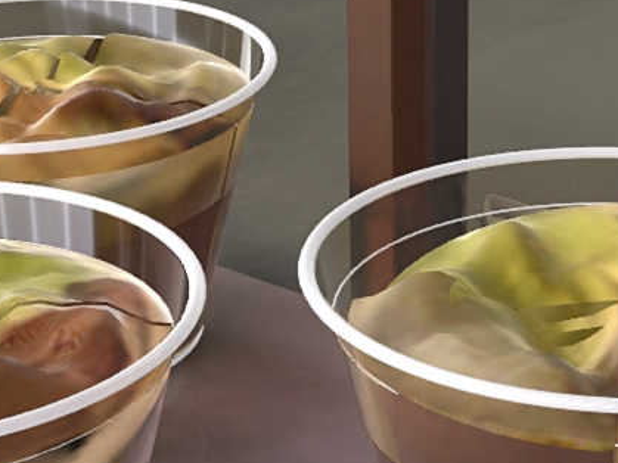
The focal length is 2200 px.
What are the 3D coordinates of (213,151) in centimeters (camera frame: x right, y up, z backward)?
(-2.7, 2.2, -61.5)

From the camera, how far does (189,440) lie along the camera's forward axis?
23.93 inches

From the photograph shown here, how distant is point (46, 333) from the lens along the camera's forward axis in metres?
0.48

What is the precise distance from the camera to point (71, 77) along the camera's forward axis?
2.144 feet

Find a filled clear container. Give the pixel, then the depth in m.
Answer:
(345, 264), 0.523 m

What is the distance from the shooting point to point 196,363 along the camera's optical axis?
0.65m

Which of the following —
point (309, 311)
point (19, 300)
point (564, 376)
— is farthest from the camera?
point (309, 311)

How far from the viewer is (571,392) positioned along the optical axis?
451 mm

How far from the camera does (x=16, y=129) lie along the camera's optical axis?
61.9 centimetres

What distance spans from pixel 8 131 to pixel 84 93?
0.079 feet

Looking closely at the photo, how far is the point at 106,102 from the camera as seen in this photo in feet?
2.02

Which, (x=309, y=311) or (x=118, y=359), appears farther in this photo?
(x=309, y=311)

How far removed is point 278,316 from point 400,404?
0.715 feet

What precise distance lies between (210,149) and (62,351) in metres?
0.14

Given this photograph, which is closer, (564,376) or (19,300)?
(564,376)

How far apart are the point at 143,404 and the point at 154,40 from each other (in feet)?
0.79

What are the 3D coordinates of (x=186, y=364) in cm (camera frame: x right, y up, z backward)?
(-3.6, -3.9, -65.2)

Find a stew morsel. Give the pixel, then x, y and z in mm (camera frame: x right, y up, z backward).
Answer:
(18, 270), at (-68, -9, -519)

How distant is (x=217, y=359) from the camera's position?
0.66 m
